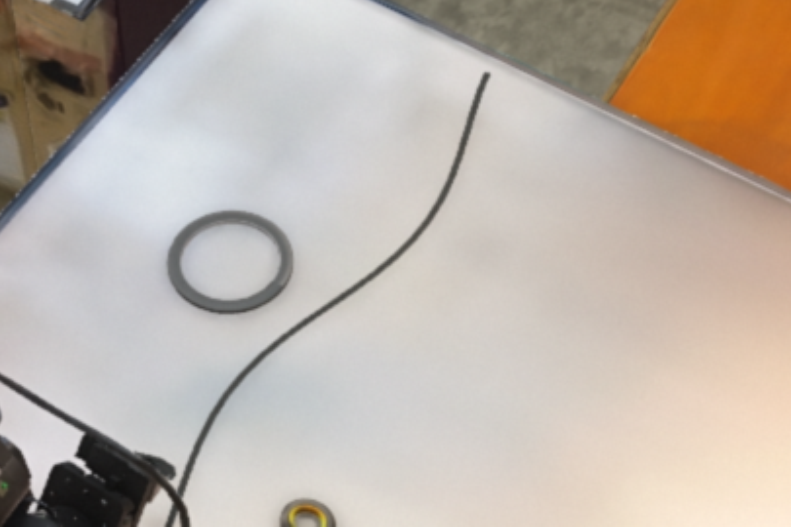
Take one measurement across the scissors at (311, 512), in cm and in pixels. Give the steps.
Physical size ≈ 3.7 cm
Opposite edges: (281, 512), (331, 512)
Apparent size = 331 - 281 = 50 px
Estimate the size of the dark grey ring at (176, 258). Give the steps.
Physical size ≈ 9.7 cm
Opposite edges: (166, 262), (292, 262)
Apparent size = 292 - 166 = 126 px
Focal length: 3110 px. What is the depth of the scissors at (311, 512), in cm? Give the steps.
Distance = focal length · physical size / apparent size = 3110 · 3.7 / 50 = 230.1 cm
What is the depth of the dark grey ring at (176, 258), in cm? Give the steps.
Distance = focal length · physical size / apparent size = 3110 · 9.7 / 126 = 239.4 cm
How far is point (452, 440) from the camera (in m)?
2.316
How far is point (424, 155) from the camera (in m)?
2.479
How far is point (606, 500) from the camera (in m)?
2.287
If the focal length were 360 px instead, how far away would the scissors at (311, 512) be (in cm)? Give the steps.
Distance = focal length · physical size / apparent size = 360 · 3.7 / 50 = 26.6 cm
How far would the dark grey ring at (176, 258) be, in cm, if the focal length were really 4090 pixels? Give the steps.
Distance = focal length · physical size / apparent size = 4090 · 9.7 / 126 = 314.9 cm
